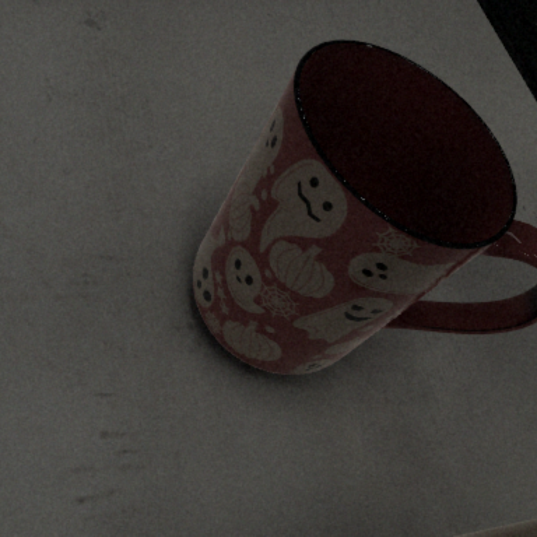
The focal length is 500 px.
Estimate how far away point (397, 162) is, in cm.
22.3
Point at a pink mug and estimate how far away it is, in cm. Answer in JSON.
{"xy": [346, 255], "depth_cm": 15.2}
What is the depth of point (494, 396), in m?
0.291
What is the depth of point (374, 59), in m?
0.187
